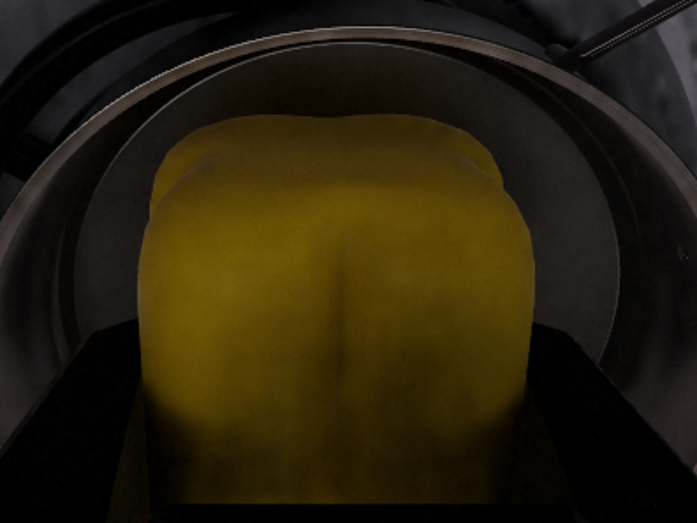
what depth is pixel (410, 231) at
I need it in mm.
109 mm
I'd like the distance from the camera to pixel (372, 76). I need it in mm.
155 mm
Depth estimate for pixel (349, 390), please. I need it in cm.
11.7 cm
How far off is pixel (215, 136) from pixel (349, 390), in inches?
1.2 in
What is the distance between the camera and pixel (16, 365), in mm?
160 mm
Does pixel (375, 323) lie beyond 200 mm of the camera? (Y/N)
N
